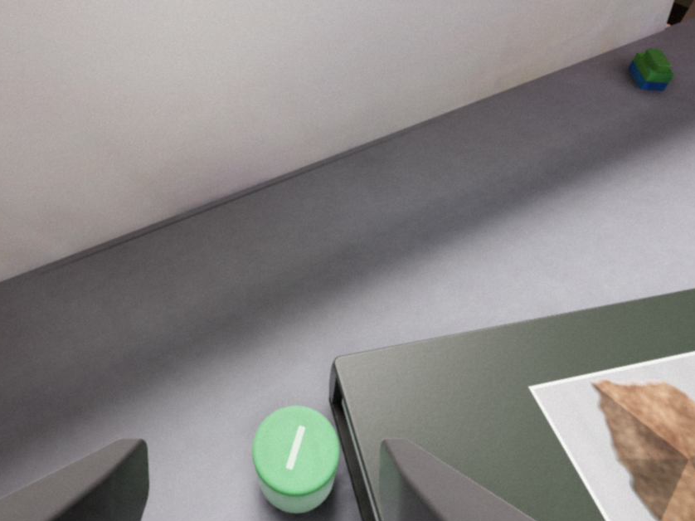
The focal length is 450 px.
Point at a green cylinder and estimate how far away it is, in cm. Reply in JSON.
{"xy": [305, 450], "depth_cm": 14.5}
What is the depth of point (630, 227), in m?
0.244
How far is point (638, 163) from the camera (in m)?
0.278
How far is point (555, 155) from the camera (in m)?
0.283
